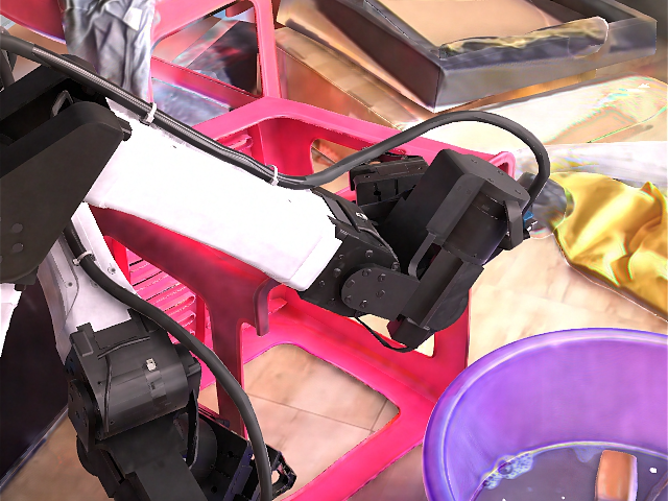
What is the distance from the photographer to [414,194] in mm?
833

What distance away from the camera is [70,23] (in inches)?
52.22

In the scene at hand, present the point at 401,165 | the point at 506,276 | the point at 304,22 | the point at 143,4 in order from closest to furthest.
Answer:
the point at 401,165
the point at 143,4
the point at 506,276
the point at 304,22

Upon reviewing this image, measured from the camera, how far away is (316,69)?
1622 mm

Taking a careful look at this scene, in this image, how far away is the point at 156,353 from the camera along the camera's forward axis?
827 mm

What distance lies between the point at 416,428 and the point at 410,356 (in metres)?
0.083

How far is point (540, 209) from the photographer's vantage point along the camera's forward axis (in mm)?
1498

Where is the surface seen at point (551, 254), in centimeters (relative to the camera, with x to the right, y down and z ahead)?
(27.8, 0.5, 149.5)

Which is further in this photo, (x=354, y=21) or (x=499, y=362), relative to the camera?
(x=354, y=21)

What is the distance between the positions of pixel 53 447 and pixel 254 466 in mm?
320

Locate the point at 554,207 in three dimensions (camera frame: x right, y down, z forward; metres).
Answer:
(0.284, -0.056, 1.506)

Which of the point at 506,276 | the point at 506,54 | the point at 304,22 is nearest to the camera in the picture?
the point at 506,276

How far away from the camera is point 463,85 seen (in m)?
1.530

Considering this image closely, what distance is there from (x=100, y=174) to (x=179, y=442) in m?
0.251

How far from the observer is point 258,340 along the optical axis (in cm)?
132.7

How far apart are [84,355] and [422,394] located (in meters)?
0.532

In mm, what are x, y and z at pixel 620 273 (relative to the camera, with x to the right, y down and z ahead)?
(348, 29, 1425)

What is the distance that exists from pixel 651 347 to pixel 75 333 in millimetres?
580

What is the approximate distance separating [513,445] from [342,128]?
350 millimetres

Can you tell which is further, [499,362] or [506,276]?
[506,276]

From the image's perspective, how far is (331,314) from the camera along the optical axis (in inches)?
52.04

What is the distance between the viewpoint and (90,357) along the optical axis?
810 mm

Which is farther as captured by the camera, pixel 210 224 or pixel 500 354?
pixel 500 354
